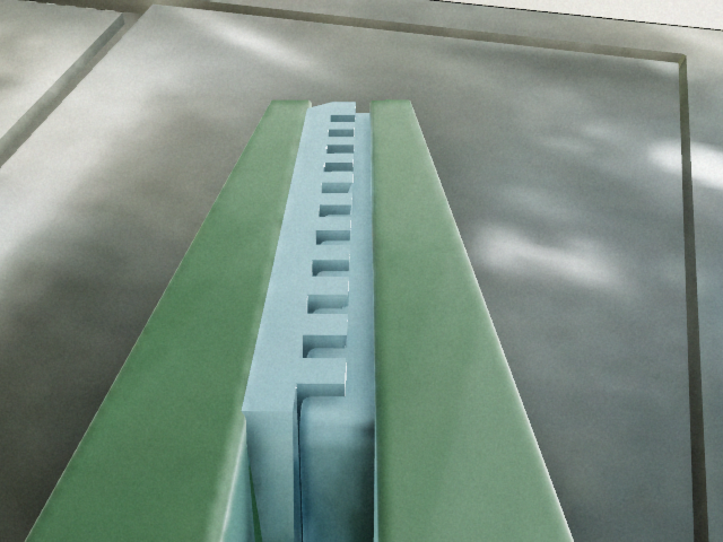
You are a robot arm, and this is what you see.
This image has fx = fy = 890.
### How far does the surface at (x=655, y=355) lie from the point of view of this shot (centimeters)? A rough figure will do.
9 centimeters

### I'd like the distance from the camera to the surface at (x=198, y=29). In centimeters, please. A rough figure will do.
14 centimeters

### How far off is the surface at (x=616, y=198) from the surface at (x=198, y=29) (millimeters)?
69 millimeters

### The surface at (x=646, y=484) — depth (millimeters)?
76 millimeters

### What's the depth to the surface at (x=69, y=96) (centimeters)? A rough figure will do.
12 centimeters

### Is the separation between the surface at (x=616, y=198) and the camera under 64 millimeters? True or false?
False

